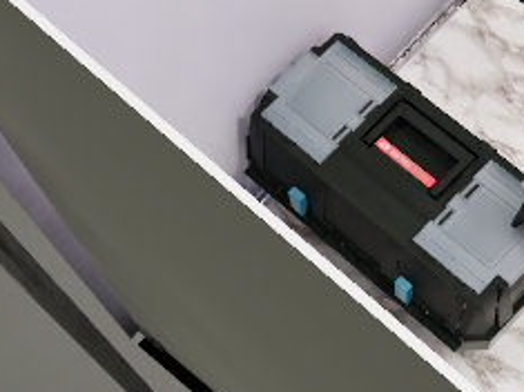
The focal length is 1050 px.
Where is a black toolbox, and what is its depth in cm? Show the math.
Position in the image: (447, 252)
Opposite edges: (346, 260), (461, 124)
Size in the image = √((461 - 346)² + (260 - 124)²) = 178 px
Actual size ≈ 22.5 cm
Depth = focal length · actual size / size in the image = 1050 · 22.5 / 178 = 132.7 cm
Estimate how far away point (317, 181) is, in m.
1.30
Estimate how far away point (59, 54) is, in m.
0.56
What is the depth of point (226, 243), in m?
0.61
